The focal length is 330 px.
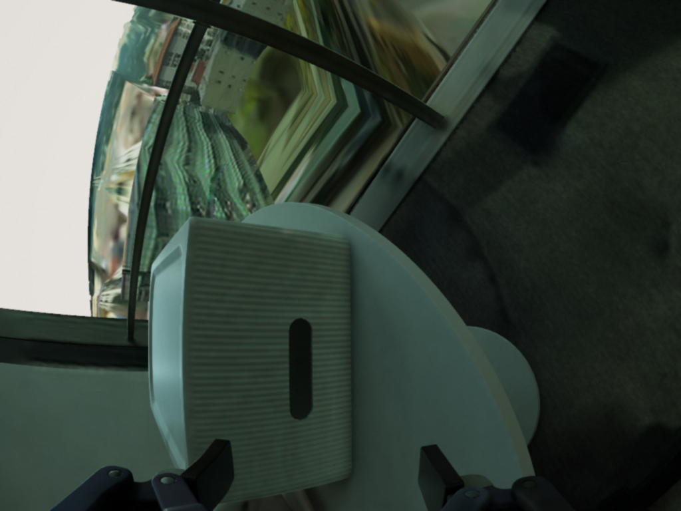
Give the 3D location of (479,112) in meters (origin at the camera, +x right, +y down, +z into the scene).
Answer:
(0.494, -0.508, 1.008)

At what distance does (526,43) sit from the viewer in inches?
33.22

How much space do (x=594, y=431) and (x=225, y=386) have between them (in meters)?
0.937

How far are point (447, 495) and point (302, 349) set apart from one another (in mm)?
325

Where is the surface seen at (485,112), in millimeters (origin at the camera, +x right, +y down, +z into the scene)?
(508, -499, 988)

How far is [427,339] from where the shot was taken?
0.254 metres

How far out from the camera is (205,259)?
0.255 meters

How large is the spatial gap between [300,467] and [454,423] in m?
0.157

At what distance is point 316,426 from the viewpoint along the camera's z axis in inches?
11.38

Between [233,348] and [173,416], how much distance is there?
5.42 inches

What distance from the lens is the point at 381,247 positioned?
308 mm

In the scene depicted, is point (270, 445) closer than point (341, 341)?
Yes

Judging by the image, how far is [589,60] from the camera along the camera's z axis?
0.670 metres

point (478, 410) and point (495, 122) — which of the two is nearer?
point (478, 410)

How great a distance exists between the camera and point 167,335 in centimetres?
33.3

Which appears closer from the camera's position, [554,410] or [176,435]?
[176,435]

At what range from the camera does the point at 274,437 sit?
262 millimetres
